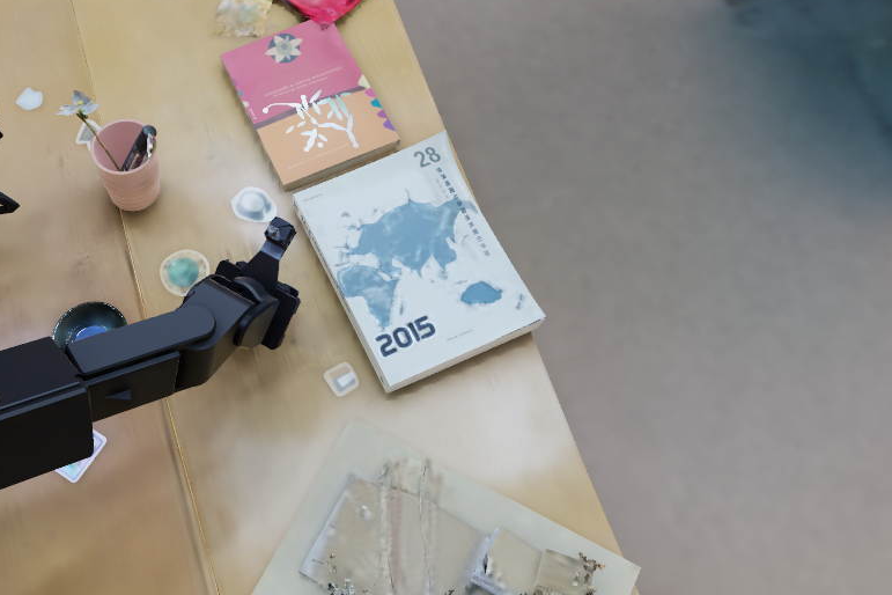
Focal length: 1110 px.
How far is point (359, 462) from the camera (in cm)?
124.4
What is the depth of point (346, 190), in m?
1.38
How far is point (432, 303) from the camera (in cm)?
130.7
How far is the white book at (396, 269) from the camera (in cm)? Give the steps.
Physical span ≈ 20.6 cm
Edges: (339, 298), (488, 225)
Span in the image = √((488 - 339)² + (298 - 225)²) = 166 px
Distance = focal length × physical span / span in the image = 1110 × 20.6 / 166 = 137.7 cm
